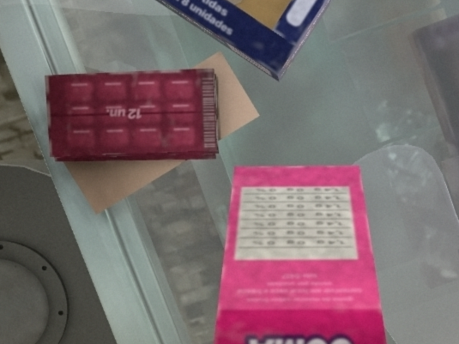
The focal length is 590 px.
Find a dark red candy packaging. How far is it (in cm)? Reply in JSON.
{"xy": [136, 115], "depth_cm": 35.2}
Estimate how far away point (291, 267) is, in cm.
20.9
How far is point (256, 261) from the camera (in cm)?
21.1
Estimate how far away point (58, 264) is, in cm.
107.5
